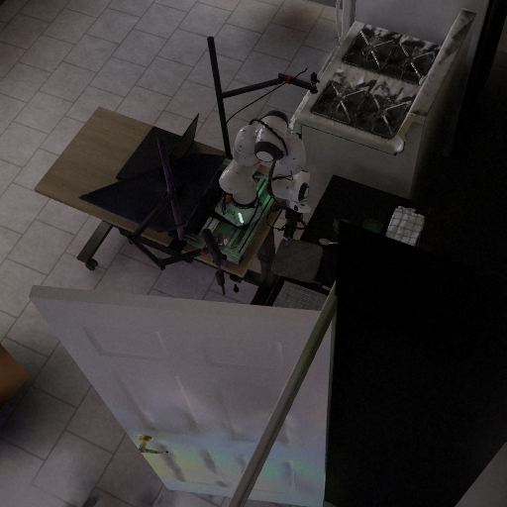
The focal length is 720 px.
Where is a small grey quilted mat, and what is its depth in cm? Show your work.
Position in the image: (300, 256)
Edge pixels: (275, 254), (319, 265)
Span in pixels = √((319 - 275)² + (265 - 254)²) = 45 px
Physical span ≈ 20.8 cm
Depth = focal length × physical span / span in pixels = 720 × 20.8 / 45 = 332.8 cm
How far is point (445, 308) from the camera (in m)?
1.505
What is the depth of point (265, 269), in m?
3.809
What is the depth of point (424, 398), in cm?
193.7
